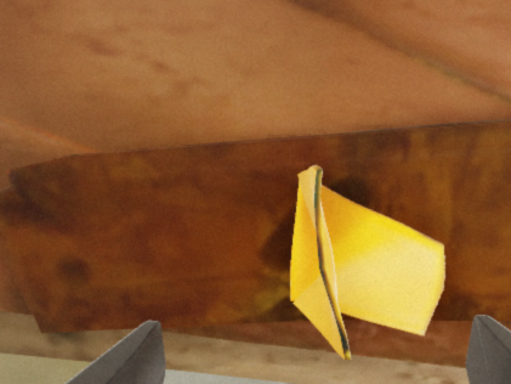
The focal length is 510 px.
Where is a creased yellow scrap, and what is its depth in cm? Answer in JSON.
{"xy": [329, 227], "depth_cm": 14.0}
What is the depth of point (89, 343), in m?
0.192
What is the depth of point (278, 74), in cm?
13.2
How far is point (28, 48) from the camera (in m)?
0.131
